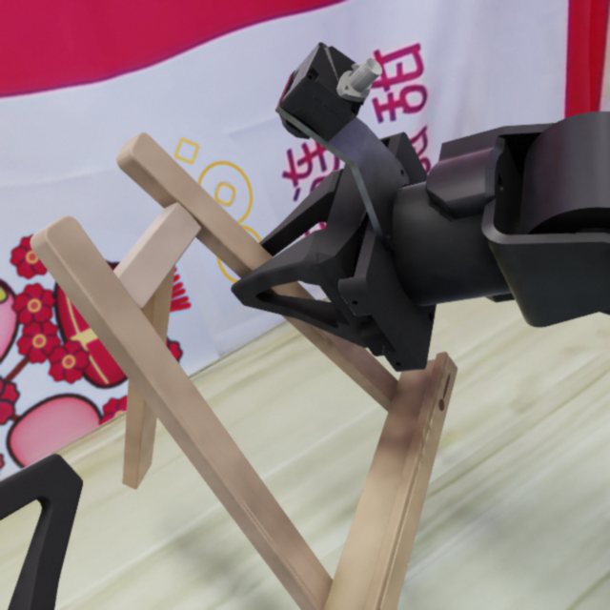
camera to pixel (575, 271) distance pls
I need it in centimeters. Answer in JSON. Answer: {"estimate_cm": 27}
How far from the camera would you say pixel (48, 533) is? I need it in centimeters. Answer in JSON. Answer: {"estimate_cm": 22}
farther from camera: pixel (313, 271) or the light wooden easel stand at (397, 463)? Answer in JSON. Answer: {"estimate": "light wooden easel stand at (397, 463)"}
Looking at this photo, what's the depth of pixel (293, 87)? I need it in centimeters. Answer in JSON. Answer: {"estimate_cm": 27}
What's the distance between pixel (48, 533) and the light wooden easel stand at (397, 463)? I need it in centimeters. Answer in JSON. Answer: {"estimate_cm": 21}
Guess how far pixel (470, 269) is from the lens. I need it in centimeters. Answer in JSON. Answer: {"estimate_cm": 30}
